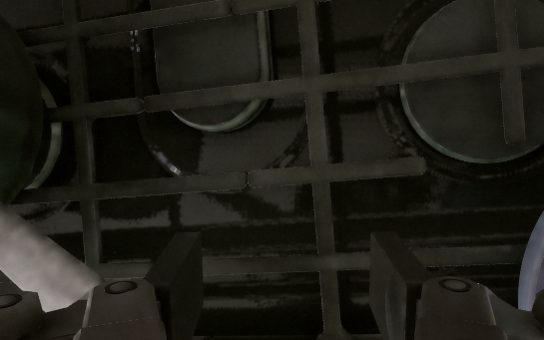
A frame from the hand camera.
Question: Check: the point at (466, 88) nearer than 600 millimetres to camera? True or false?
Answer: true

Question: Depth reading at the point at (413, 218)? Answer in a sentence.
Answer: I'd say 320 millimetres.

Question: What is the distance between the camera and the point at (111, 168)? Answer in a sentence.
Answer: That's 371 millimetres.

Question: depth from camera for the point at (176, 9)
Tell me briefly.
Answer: 287 millimetres, roughly.

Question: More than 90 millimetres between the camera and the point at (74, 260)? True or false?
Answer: true

